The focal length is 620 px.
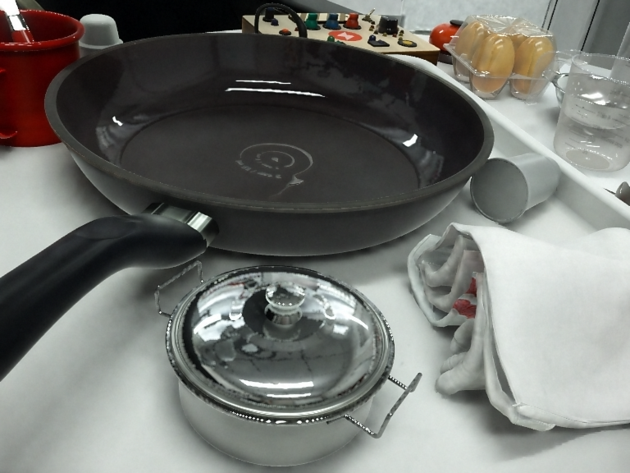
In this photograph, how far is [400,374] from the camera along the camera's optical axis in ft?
1.020

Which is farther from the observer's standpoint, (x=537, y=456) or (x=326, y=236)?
(x=326, y=236)

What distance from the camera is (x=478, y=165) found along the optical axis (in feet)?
1.277

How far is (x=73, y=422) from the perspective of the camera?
26.6cm

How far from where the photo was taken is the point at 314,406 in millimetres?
238

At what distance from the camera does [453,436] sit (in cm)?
28.2

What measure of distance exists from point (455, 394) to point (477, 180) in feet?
0.634

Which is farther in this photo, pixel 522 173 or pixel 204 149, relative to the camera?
pixel 204 149

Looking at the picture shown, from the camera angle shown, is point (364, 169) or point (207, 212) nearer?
point (207, 212)

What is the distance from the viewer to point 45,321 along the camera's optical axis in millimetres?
214

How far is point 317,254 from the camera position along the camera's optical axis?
374mm

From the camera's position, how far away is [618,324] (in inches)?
11.76

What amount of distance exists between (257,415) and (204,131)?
324 millimetres

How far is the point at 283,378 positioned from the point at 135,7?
1.164 metres

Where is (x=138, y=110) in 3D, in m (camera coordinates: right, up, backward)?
(-0.147, 0.104, -0.516)

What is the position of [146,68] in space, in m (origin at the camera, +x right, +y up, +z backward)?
(-0.143, 0.143, -0.528)

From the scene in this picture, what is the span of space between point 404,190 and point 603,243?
149 mm
